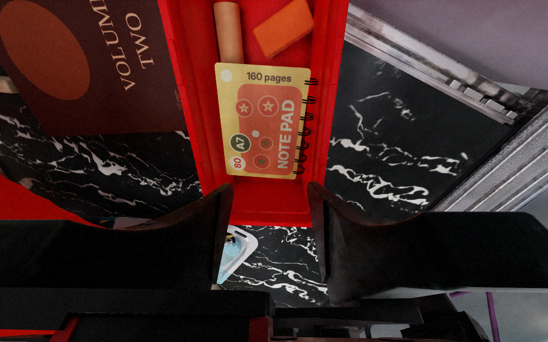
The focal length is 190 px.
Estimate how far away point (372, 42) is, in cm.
19.2
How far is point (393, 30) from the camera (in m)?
0.180
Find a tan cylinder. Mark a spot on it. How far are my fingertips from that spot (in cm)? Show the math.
Where the fingertips would meet: pixel (269, 179), depth ≈ 14.6 cm
Tan cylinder: pixel (229, 55), depth ≈ 16.7 cm
Ahead = object depth - fingertip depth = 16.7 - 14.6 = 2.1 cm
Right of the fingertips ≈ -3.6 cm
Down from the fingertips ≈ -10.7 cm
Total distance = √(ahead² + right² + down²) = √(2.1² + (-3.6)² + (-10.7)²) = 11.5 cm
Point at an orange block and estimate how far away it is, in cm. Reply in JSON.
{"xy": [292, 31], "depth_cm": 14.7}
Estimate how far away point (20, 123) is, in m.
0.234
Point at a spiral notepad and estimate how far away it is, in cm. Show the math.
Position in the image: (250, 114)
Edge pixels: (259, 176), (267, 65)
Size in pixels = √((267 - 259)² + (176 - 65)²) = 111 px
True size ≈ 10.5 cm
Depth = focal length · true size / size in pixels = 190 · 10.5 / 111 = 18.0 cm
